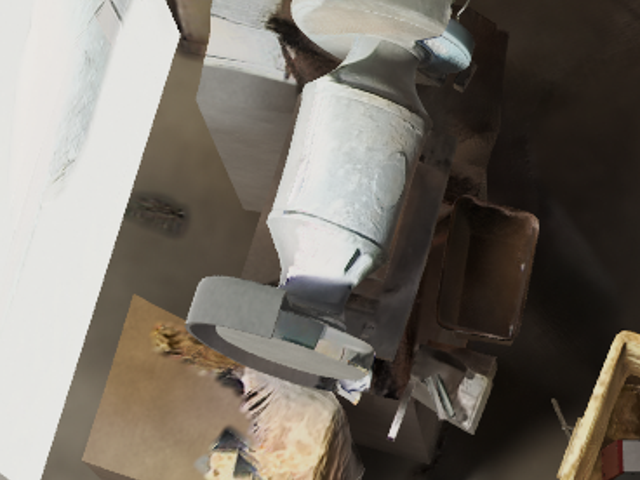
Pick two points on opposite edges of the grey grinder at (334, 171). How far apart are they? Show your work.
Physical span ≈ 15.6 cm
Edges: (288, 156), (406, 194)
Span in the image = √((406 − 288)² + (194 − 156)²) = 124 px
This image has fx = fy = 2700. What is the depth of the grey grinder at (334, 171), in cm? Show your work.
Distance = focal length × physical span ÷ span in the image = 2700 × 15.6 ÷ 124 = 339.7 cm
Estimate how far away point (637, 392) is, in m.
3.597
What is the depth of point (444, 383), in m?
3.626
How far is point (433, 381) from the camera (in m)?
3.622
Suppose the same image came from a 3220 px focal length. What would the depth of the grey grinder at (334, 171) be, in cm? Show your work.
Distance = focal length × physical span ÷ span in the image = 3220 × 15.6 ÷ 124 = 405.1 cm
